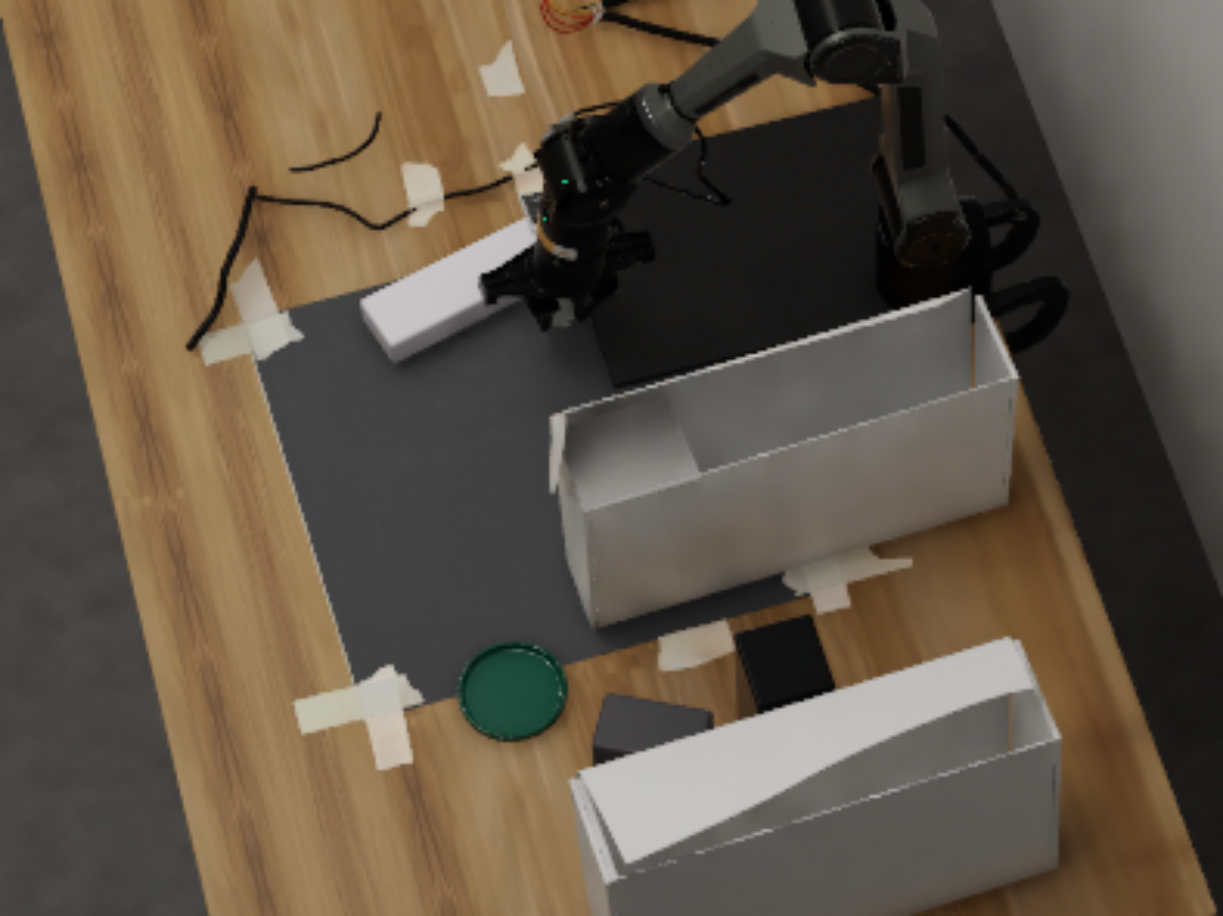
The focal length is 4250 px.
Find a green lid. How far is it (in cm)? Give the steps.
Location: (529, 687)
Edges: (457, 692), (568, 692)
Size in the image = 568 - 457 = 111 px
Actual size: about 8.7 cm
Distance from the camera = focal length * actual size / size in the image = 4250 * 8.7 / 111 = 333.1 cm
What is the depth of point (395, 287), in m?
3.52
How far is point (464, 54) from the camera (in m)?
3.69
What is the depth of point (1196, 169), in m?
3.95
